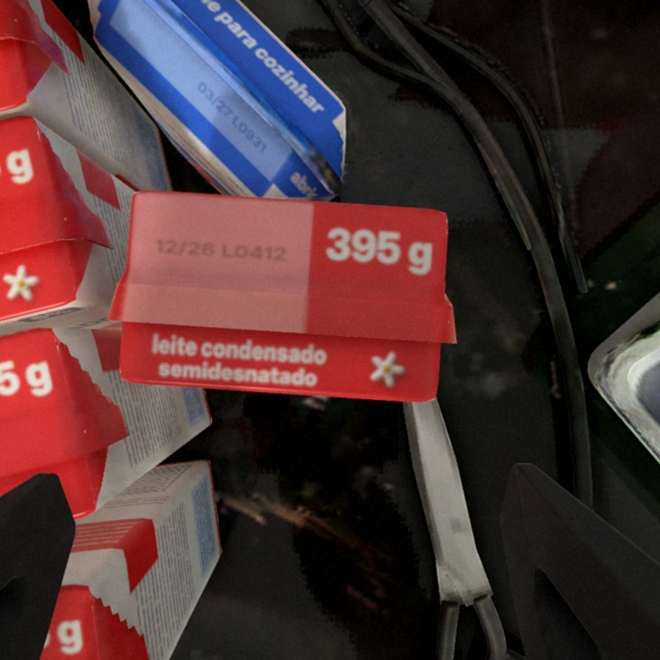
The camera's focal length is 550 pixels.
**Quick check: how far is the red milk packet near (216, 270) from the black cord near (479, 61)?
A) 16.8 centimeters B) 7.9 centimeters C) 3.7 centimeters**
A) 16.8 centimeters

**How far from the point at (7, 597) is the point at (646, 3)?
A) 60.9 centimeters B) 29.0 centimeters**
B) 29.0 centimeters

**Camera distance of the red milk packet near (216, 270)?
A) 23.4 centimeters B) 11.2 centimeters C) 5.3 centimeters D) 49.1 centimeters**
B) 11.2 centimeters

